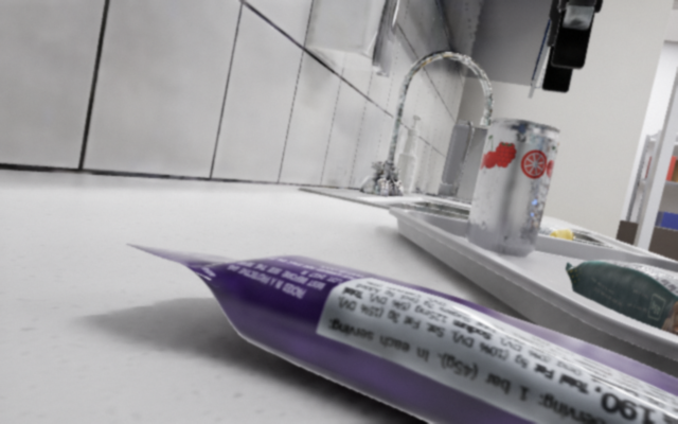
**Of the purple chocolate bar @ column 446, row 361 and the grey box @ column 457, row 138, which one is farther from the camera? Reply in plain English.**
Depth comparison of the grey box @ column 457, row 138 and the purple chocolate bar @ column 446, row 361: the farther is the grey box.

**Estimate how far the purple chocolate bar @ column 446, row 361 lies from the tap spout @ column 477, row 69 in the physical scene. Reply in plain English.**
Taking depth into account, the tap spout @ column 477, row 69 and the purple chocolate bar @ column 446, row 361 are 1.181 m apart.

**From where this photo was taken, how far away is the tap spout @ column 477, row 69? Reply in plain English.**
The depth at the tap spout @ column 477, row 69 is 1.195 m.

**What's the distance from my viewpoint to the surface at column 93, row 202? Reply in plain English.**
Relative to the camera, the surface at column 93, row 202 sits at a depth of 0.301 m.

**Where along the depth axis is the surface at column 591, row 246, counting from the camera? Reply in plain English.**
The surface at column 591, row 246 has a depth from the camera of 0.537 m.

